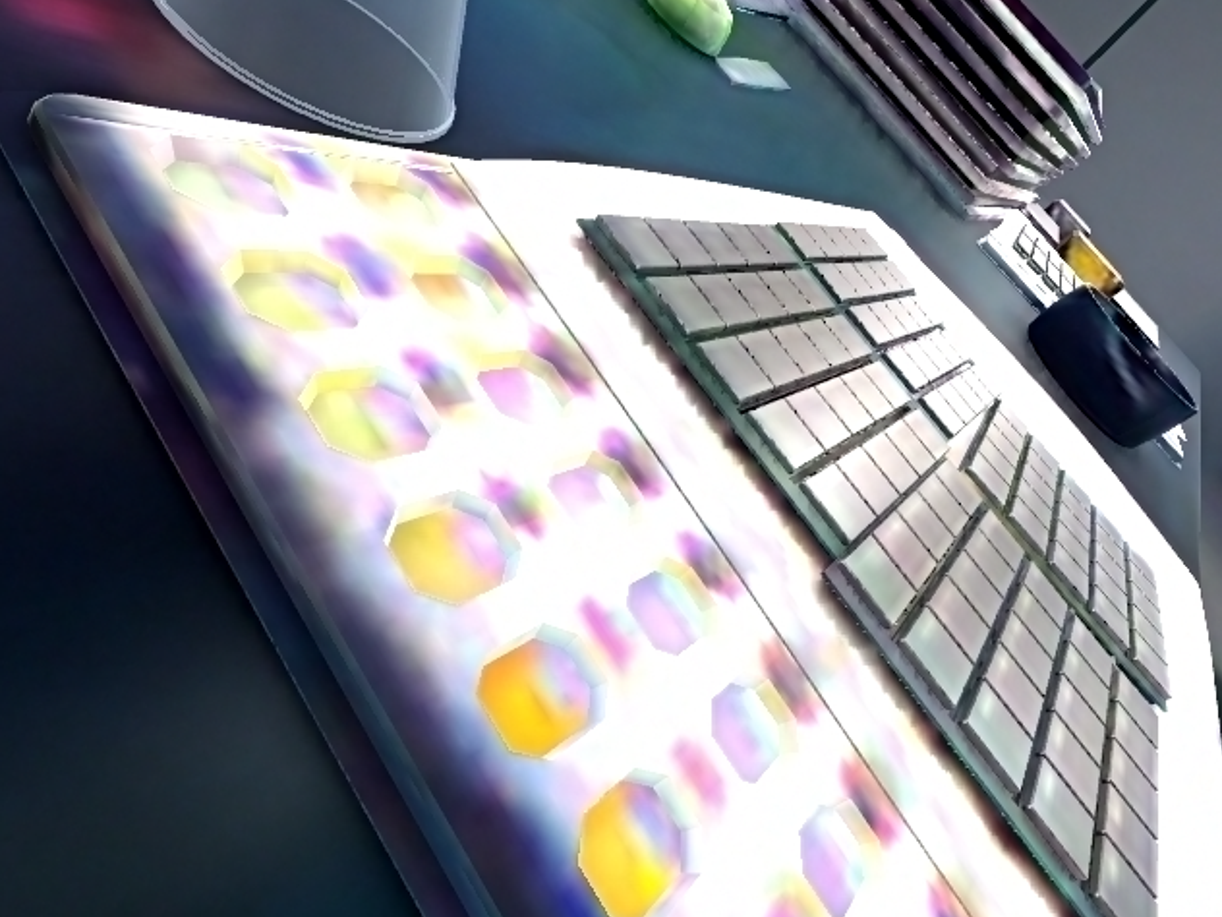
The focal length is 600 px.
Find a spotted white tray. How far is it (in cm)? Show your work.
Pixel: (497, 594)
Edges: (377, 835), (744, 584)
Span in the image = sqrt((744 - 377)^2 + (835 - 584)^2) = 445 px
Physical span: about 8.5 cm
Depth = focal length * physical span / span in the image = 600 * 8.5 / 445 = 11.5 cm
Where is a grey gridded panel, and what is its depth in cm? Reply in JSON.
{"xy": [994, 641], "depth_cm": 18.1}
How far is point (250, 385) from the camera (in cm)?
9.9
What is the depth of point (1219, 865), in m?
0.202
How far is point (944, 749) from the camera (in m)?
0.151
